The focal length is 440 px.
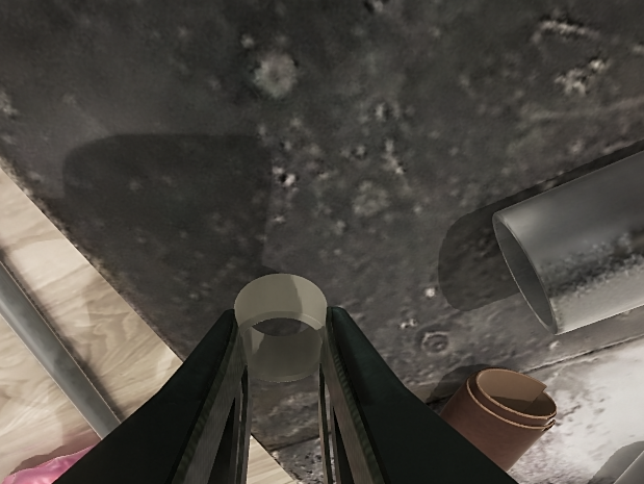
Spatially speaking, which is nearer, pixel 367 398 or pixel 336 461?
pixel 367 398

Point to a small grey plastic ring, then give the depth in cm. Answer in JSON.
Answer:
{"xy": [290, 290], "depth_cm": 9.3}

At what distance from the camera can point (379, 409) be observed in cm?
6.2

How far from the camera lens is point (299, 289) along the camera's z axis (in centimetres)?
9.4

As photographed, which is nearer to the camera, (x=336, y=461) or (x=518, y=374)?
(x=336, y=461)

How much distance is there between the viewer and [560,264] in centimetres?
9.4

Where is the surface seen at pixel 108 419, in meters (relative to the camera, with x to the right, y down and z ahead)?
(-0.244, 0.203, 0.507)

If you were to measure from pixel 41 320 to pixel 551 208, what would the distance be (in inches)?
18.44

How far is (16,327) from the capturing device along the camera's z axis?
41.1 centimetres

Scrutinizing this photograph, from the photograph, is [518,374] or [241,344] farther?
[518,374]

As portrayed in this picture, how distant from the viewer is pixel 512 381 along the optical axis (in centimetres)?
15.4

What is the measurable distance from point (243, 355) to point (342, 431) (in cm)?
3.1

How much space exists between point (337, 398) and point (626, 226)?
0.225 feet

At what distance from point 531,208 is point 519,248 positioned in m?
0.02

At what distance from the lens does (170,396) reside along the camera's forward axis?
0.07 metres

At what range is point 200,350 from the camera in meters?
0.08

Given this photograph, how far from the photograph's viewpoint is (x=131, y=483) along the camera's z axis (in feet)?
0.16

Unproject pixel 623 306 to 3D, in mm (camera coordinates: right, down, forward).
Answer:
(64, 14, 98)
